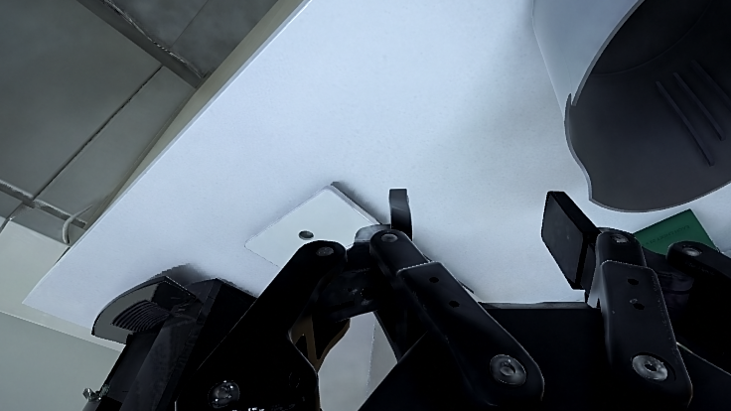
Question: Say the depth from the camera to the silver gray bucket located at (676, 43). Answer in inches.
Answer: 12.5 inches.

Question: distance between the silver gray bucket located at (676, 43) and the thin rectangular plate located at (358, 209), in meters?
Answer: 0.363 meters.

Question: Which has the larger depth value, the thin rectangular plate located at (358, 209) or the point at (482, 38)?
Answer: The thin rectangular plate located at (358, 209).

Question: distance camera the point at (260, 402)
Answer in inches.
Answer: 2.9 inches.

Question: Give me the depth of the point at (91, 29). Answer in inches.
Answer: 45.7 inches.

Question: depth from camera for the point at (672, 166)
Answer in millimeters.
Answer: 267 millimeters.

